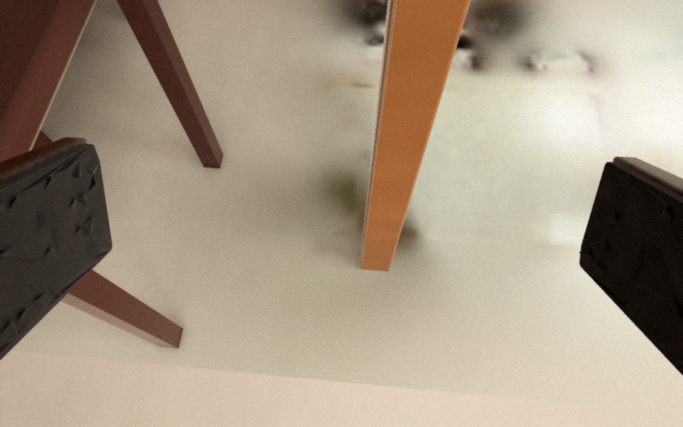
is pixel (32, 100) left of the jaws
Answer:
yes
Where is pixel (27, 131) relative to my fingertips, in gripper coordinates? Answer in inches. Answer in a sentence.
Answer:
You'd move 9.0 in left, 1.6 in down and 9.5 in forward.
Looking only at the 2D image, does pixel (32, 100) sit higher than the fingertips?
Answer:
Yes.
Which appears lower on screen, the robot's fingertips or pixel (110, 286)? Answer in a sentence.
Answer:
Pixel (110, 286) is lower in the frame.
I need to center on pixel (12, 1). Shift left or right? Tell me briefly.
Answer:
Confirmed: left.
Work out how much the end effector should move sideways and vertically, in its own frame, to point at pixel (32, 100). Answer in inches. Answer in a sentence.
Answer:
It's 8.9 in left and 0.8 in down.
